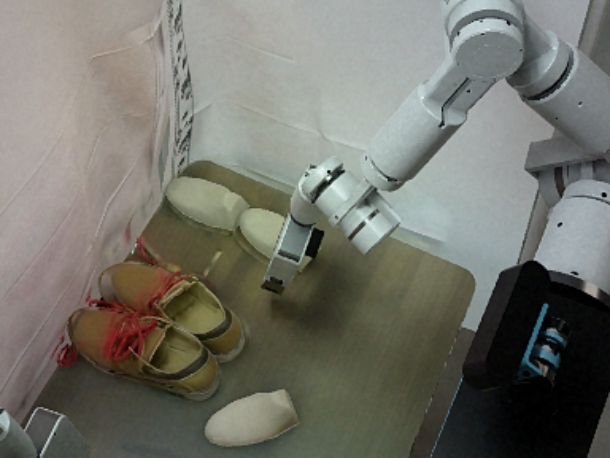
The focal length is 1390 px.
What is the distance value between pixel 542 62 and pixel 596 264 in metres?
0.276

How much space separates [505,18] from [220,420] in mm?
877

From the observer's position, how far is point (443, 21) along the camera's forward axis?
1682 mm

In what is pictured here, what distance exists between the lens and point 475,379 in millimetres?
1491

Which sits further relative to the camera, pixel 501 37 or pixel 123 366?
pixel 123 366

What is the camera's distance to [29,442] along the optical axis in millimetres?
1678

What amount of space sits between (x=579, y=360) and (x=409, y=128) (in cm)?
34.8

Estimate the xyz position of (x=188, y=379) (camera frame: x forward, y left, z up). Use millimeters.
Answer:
(2202, 186, -239)

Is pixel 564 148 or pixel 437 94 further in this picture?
pixel 564 148

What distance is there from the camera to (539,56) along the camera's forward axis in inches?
67.46

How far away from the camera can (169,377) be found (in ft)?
7.229

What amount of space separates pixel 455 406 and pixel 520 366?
0.508 feet

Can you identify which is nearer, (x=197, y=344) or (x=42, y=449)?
(x=42, y=449)

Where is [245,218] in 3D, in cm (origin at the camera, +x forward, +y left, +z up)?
(240.2, 10.3, 1.8)

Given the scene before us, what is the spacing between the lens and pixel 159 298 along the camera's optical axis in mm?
2236

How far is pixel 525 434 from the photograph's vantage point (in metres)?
1.621

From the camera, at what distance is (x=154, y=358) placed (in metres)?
2.263
